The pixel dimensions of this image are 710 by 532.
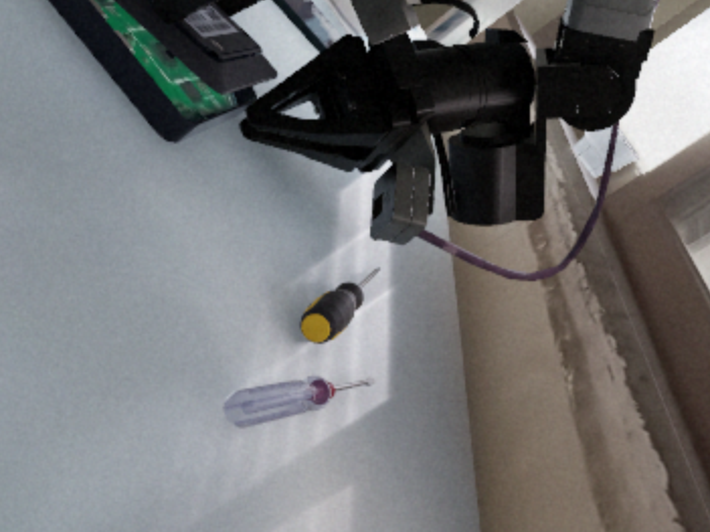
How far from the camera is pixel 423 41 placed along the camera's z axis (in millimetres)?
577

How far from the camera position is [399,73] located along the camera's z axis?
50.9 cm

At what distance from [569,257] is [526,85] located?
0.512 feet

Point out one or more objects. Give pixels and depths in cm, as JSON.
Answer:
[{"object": "clear handled screwdriver", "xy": [247, 403], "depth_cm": 34.7}, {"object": "yellow black screwdriver", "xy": [316, 320], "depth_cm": 42.8}, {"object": "black square electronics", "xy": [209, 57], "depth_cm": 44.0}]

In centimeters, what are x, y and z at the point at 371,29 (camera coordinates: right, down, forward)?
(0.9, -12.0, 42.8)

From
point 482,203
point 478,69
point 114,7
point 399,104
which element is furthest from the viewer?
point 482,203

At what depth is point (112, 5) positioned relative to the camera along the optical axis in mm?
473

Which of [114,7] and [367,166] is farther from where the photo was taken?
[367,166]

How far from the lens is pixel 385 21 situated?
425 mm

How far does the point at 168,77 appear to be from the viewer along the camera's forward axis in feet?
1.565

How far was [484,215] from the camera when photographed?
1.983 ft

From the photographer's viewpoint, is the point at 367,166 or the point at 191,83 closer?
the point at 191,83

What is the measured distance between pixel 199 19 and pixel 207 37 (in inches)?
0.76

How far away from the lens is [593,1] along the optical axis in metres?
0.532

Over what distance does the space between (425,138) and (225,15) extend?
140 millimetres

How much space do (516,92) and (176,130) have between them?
0.817 feet

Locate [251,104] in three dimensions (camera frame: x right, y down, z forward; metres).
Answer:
(-0.061, -0.098, 0.514)

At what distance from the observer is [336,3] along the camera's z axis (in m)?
0.881
